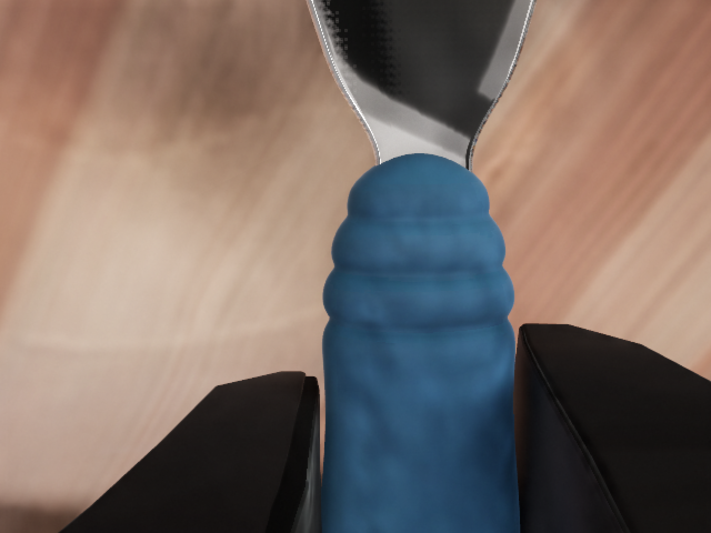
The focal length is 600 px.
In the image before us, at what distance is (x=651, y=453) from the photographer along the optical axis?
0.045 m

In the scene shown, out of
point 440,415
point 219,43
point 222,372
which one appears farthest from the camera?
point 222,372

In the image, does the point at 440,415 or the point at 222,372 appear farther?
the point at 222,372

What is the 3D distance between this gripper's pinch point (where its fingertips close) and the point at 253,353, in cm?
4.7

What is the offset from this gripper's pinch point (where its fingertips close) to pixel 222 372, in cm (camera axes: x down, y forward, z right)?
(0.3, 4.1, -3.2)

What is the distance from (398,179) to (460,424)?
24 millimetres

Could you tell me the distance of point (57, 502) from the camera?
125 mm

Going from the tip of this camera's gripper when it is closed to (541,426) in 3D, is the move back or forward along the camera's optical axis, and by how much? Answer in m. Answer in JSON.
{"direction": "back", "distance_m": 0.018}

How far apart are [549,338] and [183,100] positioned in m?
0.065

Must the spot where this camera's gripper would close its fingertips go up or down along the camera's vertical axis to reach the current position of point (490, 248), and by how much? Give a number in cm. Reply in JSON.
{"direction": "up", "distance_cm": 1.9}

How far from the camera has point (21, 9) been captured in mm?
88

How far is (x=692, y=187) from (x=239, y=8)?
0.081 m

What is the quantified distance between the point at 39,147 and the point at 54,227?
0.044ft

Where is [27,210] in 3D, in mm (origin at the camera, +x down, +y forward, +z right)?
(-9, 100, -55)

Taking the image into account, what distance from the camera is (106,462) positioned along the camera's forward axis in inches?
4.78

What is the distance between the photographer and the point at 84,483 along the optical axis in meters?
0.123

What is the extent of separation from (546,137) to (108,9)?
0.071 m

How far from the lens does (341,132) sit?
97mm

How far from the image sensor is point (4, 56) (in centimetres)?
9.0

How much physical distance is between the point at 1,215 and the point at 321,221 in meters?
0.053

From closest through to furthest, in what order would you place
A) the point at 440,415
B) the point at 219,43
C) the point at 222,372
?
the point at 440,415 → the point at 219,43 → the point at 222,372

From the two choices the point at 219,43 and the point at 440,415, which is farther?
the point at 219,43

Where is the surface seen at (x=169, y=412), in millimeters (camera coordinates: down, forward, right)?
(29, 117, -36)

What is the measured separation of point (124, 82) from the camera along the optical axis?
93 mm

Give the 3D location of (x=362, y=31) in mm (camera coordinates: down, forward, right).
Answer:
(-23, 59, 1)

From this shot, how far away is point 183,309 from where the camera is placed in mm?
108

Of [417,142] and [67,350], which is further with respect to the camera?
[67,350]
